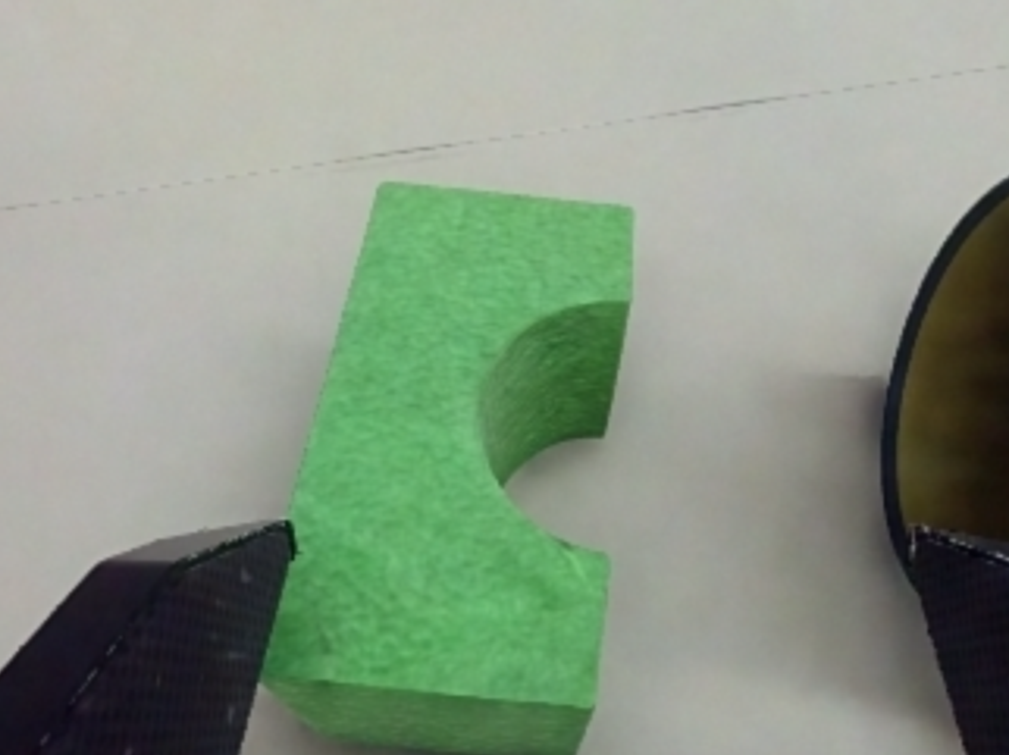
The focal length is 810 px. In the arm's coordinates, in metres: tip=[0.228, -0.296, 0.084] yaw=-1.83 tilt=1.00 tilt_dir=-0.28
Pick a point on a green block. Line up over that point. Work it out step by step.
Green block: at (499, 302)
Where the gripper would land: (582, 589)
Offset right in the picture ≈ -0.016 m
Offset up in the picture ≈ 0.055 m
Picture right, in the arm's axes = (cos(yaw), sin(yaw)) = (cos(-1.83), sin(-1.83)) = (-0.256, -0.967)
Picture up, in the arm's axes = (-sin(yaw), cos(yaw)) = (0.967, -0.256)
Move = offset right * picture right + offset up * picture up = -0.016 * (-0.256, -0.967) + 0.055 * (0.967, -0.256) = (0.057, 0.001) m
Target = tip + move = (0.228, -0.296) + (0.057, 0.001) = (0.285, -0.295) m
Distance to move = sqrt(0.057^2 + 0.001^2) = 0.057 m
Lined up before moving (within 0.02 m)? 0.057 >= 0.02, so no
